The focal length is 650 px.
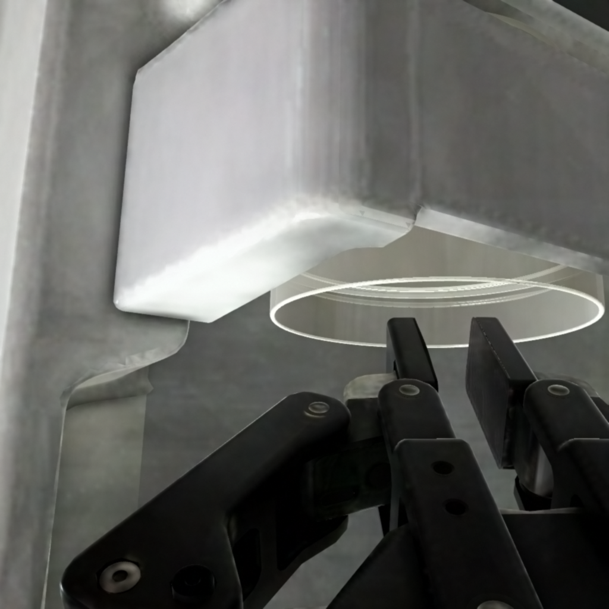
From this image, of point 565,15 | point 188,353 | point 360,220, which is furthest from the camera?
point 188,353

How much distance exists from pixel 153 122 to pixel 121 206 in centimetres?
2.0

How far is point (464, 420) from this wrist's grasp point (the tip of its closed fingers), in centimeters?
10.5

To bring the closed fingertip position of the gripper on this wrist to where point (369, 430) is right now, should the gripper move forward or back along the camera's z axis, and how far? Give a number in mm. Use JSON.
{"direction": "back", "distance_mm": 48}

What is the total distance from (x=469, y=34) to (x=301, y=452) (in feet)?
0.260

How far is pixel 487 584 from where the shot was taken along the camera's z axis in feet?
0.244

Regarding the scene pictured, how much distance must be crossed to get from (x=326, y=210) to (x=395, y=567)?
0.165 ft

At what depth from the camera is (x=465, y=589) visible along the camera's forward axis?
0.074 metres

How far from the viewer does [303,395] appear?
0.124 metres

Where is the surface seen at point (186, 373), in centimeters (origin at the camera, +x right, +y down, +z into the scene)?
(-3.8, 2.2, 20.7)

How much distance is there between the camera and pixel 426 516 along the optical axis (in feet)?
0.281

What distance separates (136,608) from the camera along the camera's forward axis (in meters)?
0.078

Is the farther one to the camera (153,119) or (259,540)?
(153,119)

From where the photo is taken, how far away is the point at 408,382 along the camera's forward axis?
12.7cm

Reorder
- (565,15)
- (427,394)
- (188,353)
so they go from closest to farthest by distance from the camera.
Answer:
(427,394) → (565,15) → (188,353)

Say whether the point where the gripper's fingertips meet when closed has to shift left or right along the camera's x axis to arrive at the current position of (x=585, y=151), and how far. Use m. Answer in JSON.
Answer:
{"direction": "right", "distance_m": 0.020}

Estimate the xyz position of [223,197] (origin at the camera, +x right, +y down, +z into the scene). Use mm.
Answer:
(-14, -18, 111)

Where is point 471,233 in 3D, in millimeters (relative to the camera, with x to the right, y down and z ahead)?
(29, -12, 112)

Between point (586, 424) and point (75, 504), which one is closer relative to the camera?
point (586, 424)

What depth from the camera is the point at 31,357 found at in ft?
0.413

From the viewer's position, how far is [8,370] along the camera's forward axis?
4.91 inches

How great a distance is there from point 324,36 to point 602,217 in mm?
65

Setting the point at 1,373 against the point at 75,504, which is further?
the point at 75,504

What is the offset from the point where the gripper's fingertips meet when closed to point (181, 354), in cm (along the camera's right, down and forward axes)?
(-7.5, 0.4, 3.7)

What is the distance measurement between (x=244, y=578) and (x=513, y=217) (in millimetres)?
76

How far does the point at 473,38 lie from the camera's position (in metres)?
0.116

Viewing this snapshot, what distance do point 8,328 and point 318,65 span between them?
0.078 m
